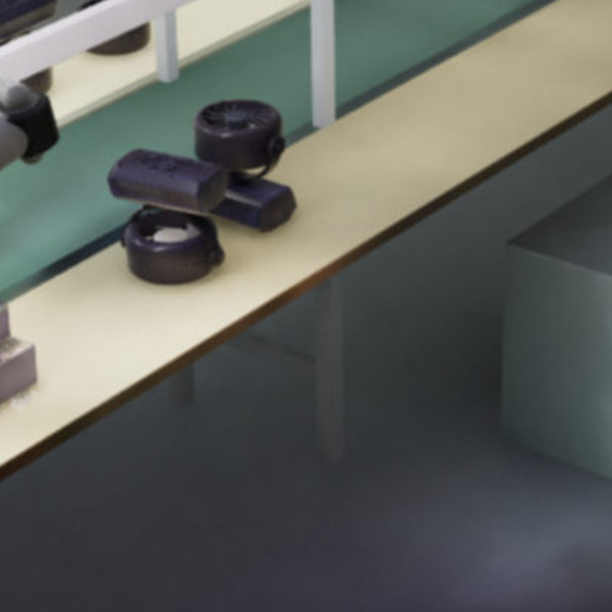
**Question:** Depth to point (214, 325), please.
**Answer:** Looks like 13.8 ft.

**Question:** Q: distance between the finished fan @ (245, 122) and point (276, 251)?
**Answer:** Around 0.8 ft.

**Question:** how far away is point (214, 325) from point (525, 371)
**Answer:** Straight line: 3.8 ft.

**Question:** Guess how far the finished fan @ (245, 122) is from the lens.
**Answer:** Close to 14.7 ft.

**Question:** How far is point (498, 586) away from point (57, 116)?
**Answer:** approx 4.1 ft

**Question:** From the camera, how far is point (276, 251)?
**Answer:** Depth: 14.6 ft.

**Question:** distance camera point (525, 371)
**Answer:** 17.0 ft from the camera.

